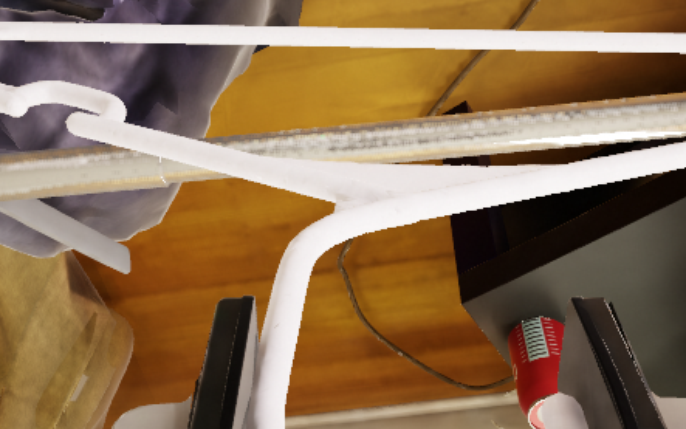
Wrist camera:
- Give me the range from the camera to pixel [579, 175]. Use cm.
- Roughly 22.8 cm.
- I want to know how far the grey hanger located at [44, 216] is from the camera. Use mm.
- That's 574 mm.
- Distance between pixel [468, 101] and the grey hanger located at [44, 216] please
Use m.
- Straight line: 0.843 m.
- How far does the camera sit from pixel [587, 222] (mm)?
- Close to 934 mm.
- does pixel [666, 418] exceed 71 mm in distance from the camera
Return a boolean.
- True
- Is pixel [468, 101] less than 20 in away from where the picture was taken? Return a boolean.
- False
